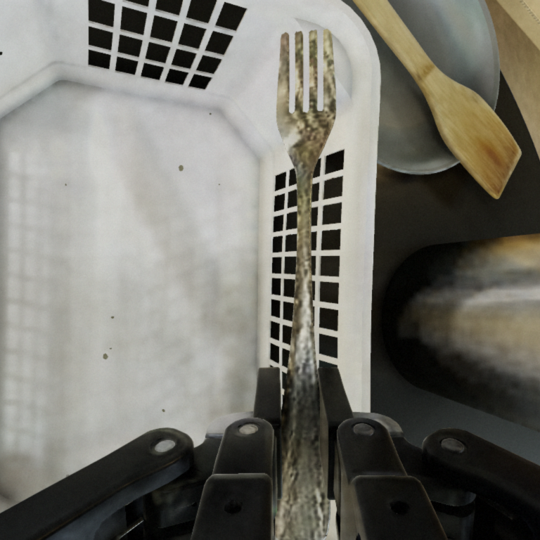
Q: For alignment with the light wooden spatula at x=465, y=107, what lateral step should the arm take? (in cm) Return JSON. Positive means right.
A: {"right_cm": 14.8}
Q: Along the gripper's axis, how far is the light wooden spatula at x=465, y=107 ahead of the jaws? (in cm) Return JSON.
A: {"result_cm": 23.6}
